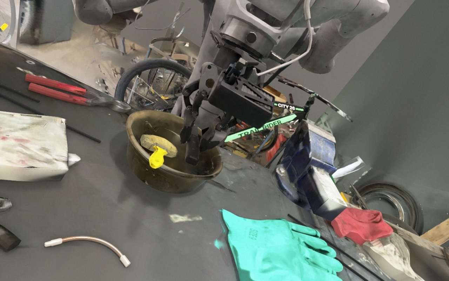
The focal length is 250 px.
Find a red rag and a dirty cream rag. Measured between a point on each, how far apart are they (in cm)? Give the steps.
Red rag: at (356, 228), depth ≈ 61.6 cm
Dirty cream rag: at (384, 255), depth ≈ 58.0 cm
Difference in the image plane ≈ 6.9 cm
Depth difference = 61.6 - 58.0 = 3.6 cm
Total distance = √(difference in the image plane² + depth difference²) = √(6.9² + 3.6²) = 7.8 cm
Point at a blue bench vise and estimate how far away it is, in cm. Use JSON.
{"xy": [285, 177], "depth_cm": 65.3}
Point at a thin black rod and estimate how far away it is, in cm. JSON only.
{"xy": [326, 240], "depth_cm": 55.7}
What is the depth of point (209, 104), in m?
0.874
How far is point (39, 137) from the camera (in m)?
0.352
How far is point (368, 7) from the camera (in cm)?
47.9
